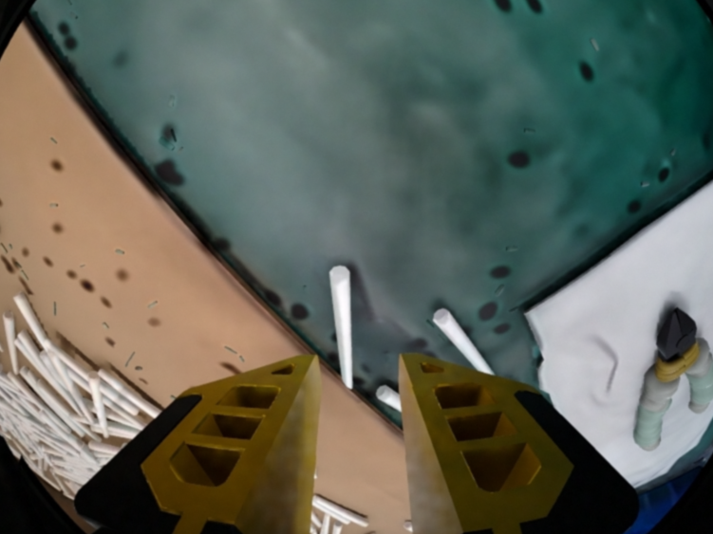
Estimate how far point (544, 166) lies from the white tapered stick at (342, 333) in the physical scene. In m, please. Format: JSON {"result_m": 0.081}
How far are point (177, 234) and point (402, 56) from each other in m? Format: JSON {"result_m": 0.080}
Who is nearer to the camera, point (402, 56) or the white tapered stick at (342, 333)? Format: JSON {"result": "point (402, 56)"}
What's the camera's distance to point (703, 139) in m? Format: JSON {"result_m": 0.082}
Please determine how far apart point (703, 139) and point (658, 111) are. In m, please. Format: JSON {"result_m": 0.029}
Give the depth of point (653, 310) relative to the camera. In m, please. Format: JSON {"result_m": 0.115}
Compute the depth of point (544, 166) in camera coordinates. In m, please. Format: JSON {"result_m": 0.092}
